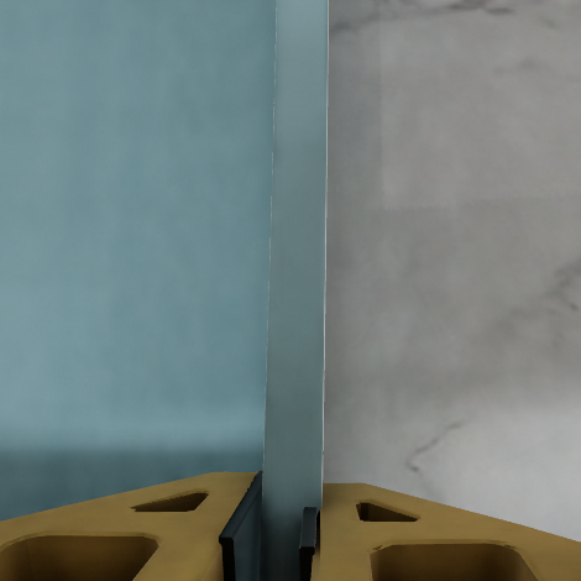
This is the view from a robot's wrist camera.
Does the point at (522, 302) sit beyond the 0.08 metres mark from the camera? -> yes
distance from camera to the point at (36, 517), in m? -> approximately 0.068 metres
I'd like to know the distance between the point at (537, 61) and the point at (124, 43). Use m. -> approximately 0.090 metres
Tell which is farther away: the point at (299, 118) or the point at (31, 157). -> the point at (31, 157)
